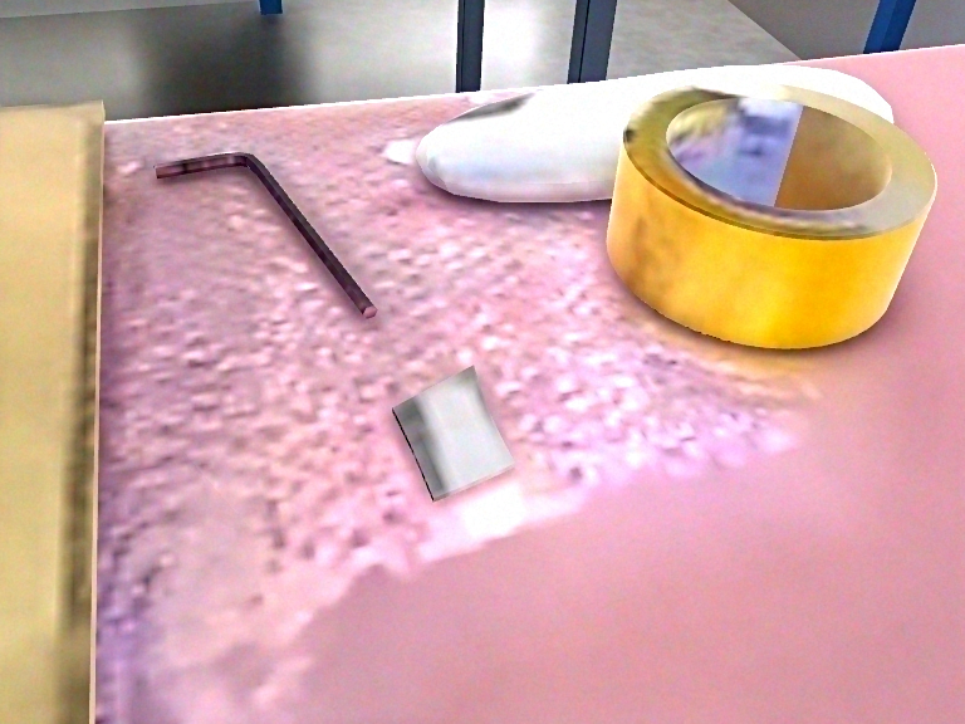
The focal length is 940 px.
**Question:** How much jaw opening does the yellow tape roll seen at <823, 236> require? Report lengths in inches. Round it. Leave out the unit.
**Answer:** 4

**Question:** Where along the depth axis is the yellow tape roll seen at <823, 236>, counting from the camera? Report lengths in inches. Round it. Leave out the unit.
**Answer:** 11

